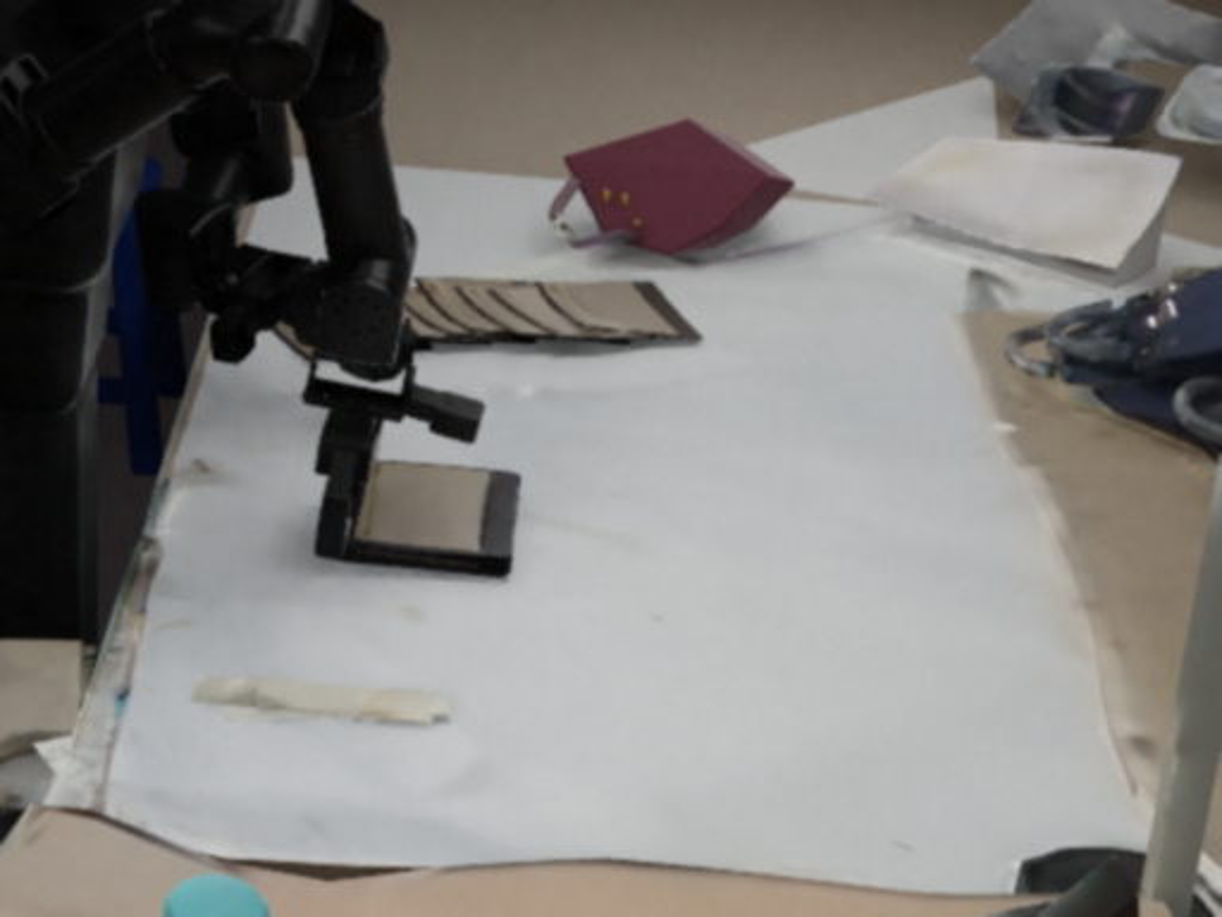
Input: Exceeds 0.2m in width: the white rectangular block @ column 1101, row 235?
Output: No.
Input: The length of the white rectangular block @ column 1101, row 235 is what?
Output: 0.36m.
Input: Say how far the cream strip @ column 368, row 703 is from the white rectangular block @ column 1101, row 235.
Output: 1.51m.
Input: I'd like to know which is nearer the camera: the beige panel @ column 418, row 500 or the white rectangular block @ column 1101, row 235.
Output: The beige panel.
